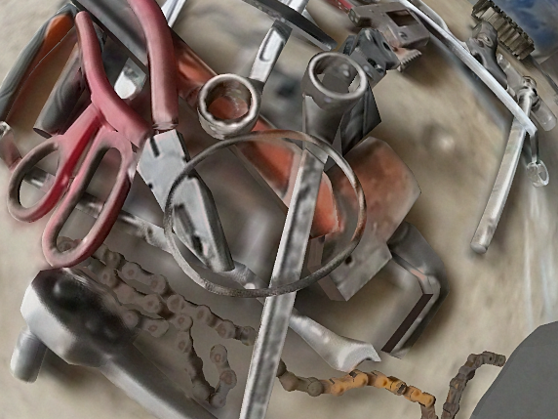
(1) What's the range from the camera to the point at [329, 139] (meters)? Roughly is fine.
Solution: 0.12 meters.
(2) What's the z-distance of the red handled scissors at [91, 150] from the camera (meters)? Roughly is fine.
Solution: 0.13 meters.
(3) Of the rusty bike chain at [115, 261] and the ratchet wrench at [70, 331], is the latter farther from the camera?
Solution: No.
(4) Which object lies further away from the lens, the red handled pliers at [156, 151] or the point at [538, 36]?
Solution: The point at [538, 36].
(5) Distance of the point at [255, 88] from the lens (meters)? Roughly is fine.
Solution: 0.12 meters.
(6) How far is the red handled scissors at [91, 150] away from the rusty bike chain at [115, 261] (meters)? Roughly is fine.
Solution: 0.06 meters.
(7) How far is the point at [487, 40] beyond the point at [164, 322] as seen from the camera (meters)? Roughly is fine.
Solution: 0.08 meters.
